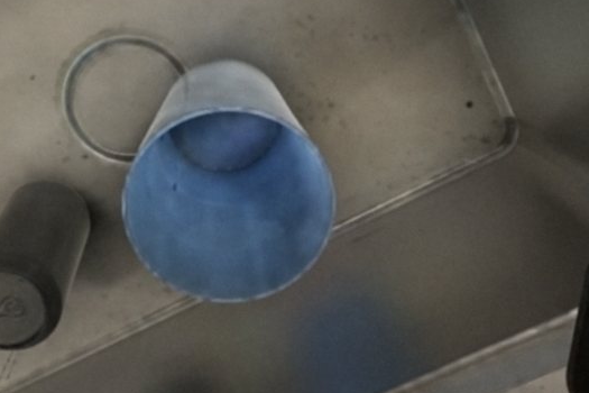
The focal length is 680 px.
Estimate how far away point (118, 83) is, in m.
0.213
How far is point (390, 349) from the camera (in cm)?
17.6
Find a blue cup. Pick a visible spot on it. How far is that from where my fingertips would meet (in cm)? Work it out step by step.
Where the fingertips would meet: at (246, 256), depth ≈ 10.3 cm
Blue cup: at (264, 199), depth ≈ 19.5 cm
Forward = object depth - fingertip depth = 19.5 - 10.3 = 9.2 cm
Right of the fingertips ≈ 1.2 cm
Down from the fingertips ≈ 0.3 cm
Straight-line distance = sqrt(forward^2 + right^2 + down^2) = sqrt(9.2^2 + 1.2^2 + 0.3^2) = 9.3 cm
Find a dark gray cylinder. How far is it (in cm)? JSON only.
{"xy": [27, 258], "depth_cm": 17.4}
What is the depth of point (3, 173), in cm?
22.2
